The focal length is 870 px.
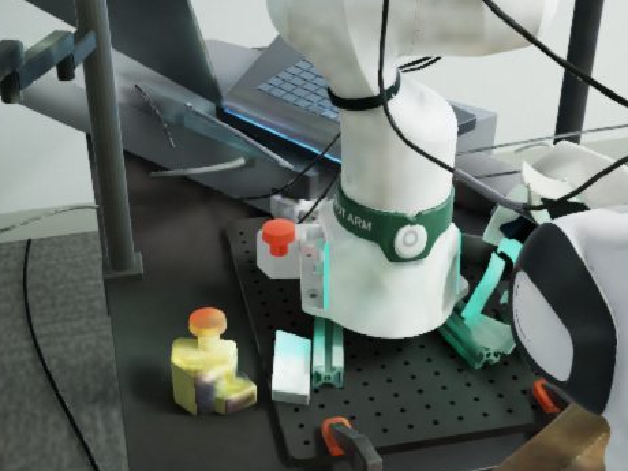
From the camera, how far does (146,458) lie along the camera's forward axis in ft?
2.72

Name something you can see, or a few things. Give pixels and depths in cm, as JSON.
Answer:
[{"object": "emergency stop box", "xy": [206, 382], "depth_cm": 85.7}, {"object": "white rectangular block", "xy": [292, 347], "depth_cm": 93.1}]

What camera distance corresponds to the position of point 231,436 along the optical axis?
0.85 m

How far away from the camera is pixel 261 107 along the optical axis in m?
1.28

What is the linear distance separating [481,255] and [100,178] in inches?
18.69

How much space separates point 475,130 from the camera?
4.297ft

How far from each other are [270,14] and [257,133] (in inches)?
18.92

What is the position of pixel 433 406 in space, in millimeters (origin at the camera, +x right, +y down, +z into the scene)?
(121, 173, 879)

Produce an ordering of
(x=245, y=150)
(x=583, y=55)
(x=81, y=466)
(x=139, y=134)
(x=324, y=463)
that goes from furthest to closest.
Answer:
(x=81, y=466) > (x=139, y=134) > (x=245, y=150) > (x=583, y=55) > (x=324, y=463)

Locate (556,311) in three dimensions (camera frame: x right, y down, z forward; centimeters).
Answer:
(12.0, 3.8, 43.2)

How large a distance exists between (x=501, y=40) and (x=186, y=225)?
580 millimetres

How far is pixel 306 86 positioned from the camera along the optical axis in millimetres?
1347

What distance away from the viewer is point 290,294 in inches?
40.98

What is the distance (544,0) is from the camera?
733 mm

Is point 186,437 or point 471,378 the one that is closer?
point 186,437

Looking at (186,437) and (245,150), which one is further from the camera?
(245,150)

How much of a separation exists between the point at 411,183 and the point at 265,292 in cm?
29.7

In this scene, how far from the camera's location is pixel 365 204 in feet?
2.75
